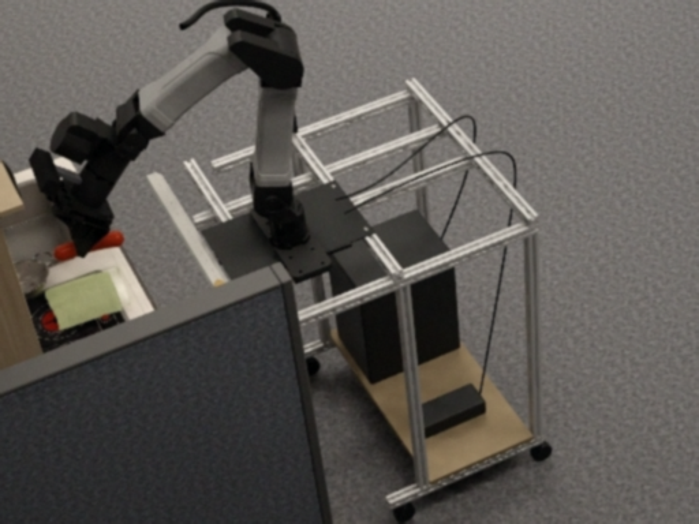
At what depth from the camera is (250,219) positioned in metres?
2.717

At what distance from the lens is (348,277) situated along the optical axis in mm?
3020

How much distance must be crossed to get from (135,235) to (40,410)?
5.100 feet

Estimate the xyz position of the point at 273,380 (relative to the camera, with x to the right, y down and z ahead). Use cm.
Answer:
(-11.2, 17.5, 234.5)

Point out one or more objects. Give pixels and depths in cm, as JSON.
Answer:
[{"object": "hotdog", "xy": [107, 242], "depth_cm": 257.0}, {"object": "green cloth", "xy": [67, 309], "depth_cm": 259.1}]

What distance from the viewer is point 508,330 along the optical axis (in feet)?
11.025

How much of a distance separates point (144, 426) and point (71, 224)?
0.396 meters

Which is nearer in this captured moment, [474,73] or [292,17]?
[474,73]

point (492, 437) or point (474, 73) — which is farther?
point (474, 73)

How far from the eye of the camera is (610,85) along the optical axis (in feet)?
12.960

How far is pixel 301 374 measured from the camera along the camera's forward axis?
2361mm

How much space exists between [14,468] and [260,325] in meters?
0.399

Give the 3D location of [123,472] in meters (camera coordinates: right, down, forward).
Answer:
(-0.332, 0.310, 2.324)

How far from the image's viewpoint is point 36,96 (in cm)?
415.5

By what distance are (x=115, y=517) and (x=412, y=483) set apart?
854 millimetres

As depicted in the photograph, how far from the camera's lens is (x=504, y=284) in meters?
3.465

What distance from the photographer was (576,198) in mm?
3650

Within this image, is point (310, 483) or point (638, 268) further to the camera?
point (638, 268)
